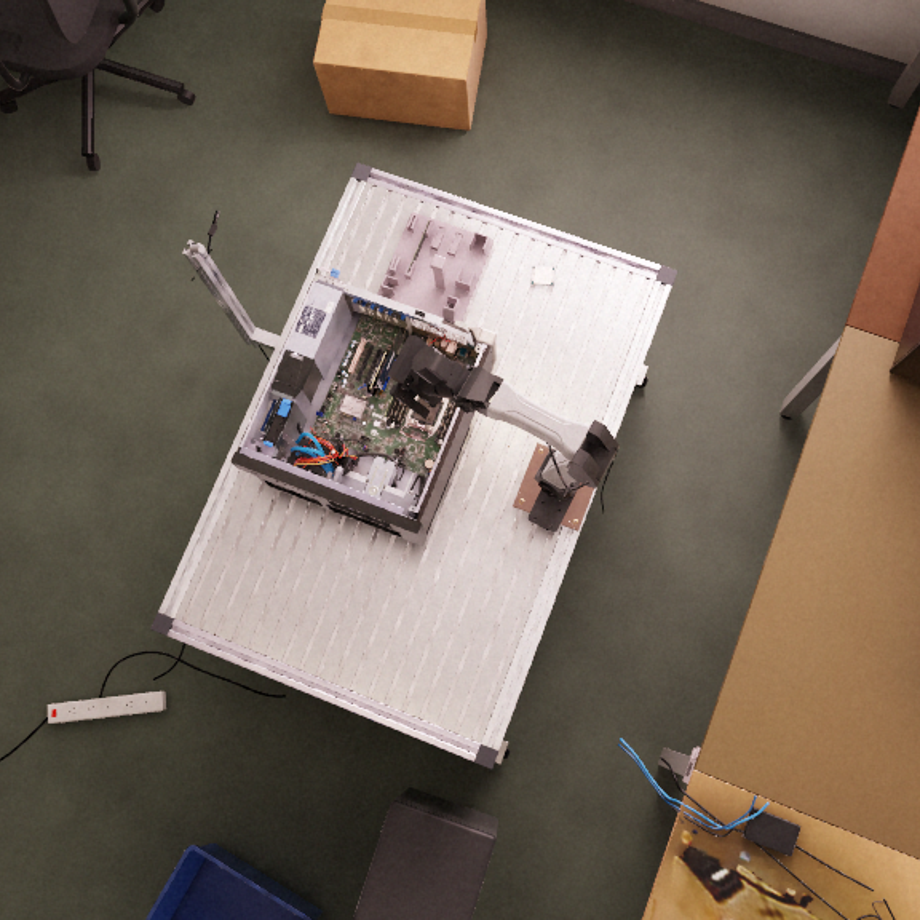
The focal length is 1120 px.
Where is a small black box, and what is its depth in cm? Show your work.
Location: (769, 823)
Endpoints: (745, 821), (796, 841)
Apparent size = √((796 - 745)² + (841 - 821)²) = 55 px
Actual size ≈ 11.0 cm
Depth = focal length · actual size / apparent size = 1120 · 11.0 / 55 = 224.0 cm
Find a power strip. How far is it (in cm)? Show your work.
Location: (154, 698)
Endpoints: (48, 714), (165, 700)
Apparent size = √((165 - 48)² + (714 - 700)²) = 118 px
Actual size ≈ 34.4 cm
Depth = focal length · actual size / apparent size = 1120 · 34.4 / 118 = 326.5 cm
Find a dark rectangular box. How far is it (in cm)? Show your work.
Location: (433, 848)
Endpoints: (375, 851), (482, 886)
Apparent size = √((482 - 375)² + (886 - 851)²) = 113 px
Actual size ≈ 26.9 cm
Depth = focal length · actual size / apparent size = 1120 · 26.9 / 113 = 266.6 cm
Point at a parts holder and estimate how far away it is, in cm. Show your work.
Location: (449, 289)
Endpoints: (396, 250), (477, 283)
Apparent size = √((477 - 396)² + (283 - 250)²) = 87 px
Actual size ≈ 20.7 cm
Depth = focal length · actual size / apparent size = 1120 · 20.7 / 87 = 266.5 cm
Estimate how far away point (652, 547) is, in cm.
325.6
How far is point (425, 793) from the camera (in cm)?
311.3
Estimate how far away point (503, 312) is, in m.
2.59
